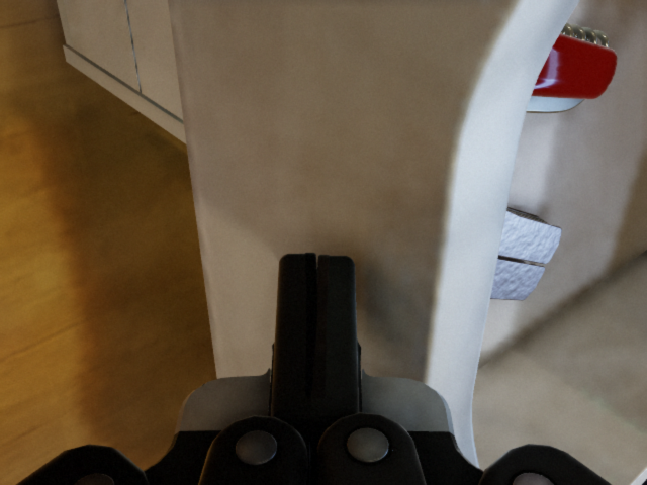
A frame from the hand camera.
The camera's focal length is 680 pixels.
Point (349, 118) lies at roughly 107 mm from the camera.
Point (549, 302) lies at roughly 317 mm from the camera.
Point (257, 453) lies at roughly 78 mm from the camera.
Point (263, 136) lies at roughly 130 mm from the camera.
